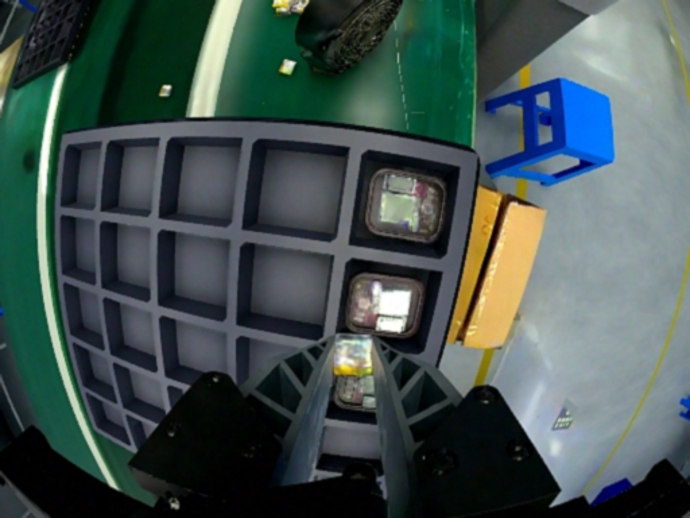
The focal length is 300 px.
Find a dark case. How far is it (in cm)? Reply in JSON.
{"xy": [371, 312], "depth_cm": 16.4}
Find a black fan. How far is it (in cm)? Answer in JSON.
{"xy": [351, 18], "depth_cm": 22.1}
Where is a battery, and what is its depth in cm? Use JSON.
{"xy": [360, 346], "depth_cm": 11.7}
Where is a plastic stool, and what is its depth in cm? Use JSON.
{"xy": [582, 124], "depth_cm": 57.4}
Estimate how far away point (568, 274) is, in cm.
109.2
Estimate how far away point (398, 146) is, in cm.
13.8
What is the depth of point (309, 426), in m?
0.063
